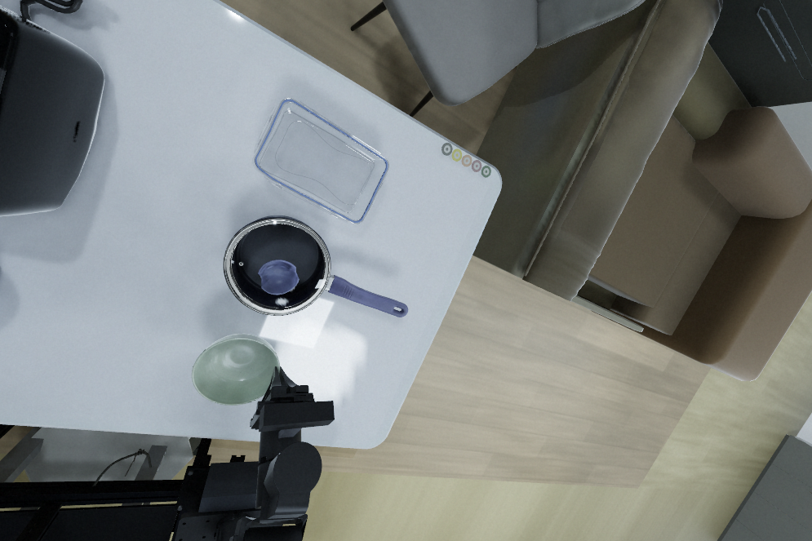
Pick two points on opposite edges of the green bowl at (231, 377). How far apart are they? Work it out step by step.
True size ≈ 13.5 cm
Opposite edges: (213, 402), (258, 336)
Size in the image = √((258 - 213)² + (402 - 336)²) = 80 px
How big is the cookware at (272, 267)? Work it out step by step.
True size ≈ 16.4 cm
Opposite edges: (227, 283), (327, 250)
Size in the image = √((327 - 227)² + (283 - 250)²) = 105 px
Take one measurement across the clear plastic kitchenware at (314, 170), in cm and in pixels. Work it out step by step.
True size ≈ 13.4 cm
Opposite edges: (300, 198), (338, 125)
Size in the image = √((338 - 300)² + (198 - 125)²) = 82 px
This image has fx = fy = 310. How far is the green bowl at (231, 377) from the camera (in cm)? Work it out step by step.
Distance from the camera = focal length × true size / size in the image = 310 × 13.5 / 80 = 52.3 cm
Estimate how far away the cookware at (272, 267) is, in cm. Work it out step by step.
Distance from the camera = focal length × true size / size in the image = 310 × 16.4 / 105 = 48.4 cm
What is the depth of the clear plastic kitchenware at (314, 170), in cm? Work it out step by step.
Distance from the camera = focal length × true size / size in the image = 310 × 13.4 / 82 = 50.7 cm
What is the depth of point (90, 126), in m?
0.440
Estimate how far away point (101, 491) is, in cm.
67.1
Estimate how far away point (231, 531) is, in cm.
61.3
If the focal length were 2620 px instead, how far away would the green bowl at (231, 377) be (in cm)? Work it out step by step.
Distance from the camera = focal length × true size / size in the image = 2620 × 13.5 / 80 = 442.1 cm
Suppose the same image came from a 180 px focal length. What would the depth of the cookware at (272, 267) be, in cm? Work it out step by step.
Distance from the camera = focal length × true size / size in the image = 180 × 16.4 / 105 = 28.1 cm
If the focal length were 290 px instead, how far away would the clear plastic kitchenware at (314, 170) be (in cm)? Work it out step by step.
Distance from the camera = focal length × true size / size in the image = 290 × 13.4 / 82 = 47.4 cm
